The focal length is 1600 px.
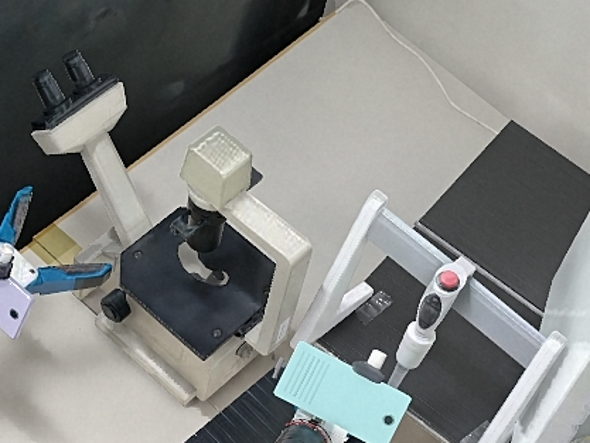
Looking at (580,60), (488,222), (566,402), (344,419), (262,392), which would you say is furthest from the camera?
(580,60)

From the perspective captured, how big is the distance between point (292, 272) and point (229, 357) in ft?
0.945

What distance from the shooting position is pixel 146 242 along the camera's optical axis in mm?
2133

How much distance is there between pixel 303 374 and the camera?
1.876 metres

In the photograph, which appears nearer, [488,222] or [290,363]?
[290,363]

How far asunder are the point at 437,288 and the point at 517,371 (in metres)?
0.337

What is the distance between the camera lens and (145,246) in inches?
83.81

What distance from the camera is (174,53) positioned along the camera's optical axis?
2.491 metres

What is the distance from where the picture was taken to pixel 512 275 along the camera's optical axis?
2.224m

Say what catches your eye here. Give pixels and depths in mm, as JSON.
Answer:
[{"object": "beige microscope", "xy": [178, 326], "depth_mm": 2066}]

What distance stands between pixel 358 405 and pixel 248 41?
94.2cm

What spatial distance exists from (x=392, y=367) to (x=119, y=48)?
0.637m

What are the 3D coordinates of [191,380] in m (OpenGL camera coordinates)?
(-0.142, -0.218, -2.195)

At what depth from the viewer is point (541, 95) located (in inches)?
99.45

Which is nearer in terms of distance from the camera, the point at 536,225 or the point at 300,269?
the point at 300,269

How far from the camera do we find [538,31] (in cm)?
244.9

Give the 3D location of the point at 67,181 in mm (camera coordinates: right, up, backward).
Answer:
(-360, 63, -2516)

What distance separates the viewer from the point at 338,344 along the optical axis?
2115 millimetres
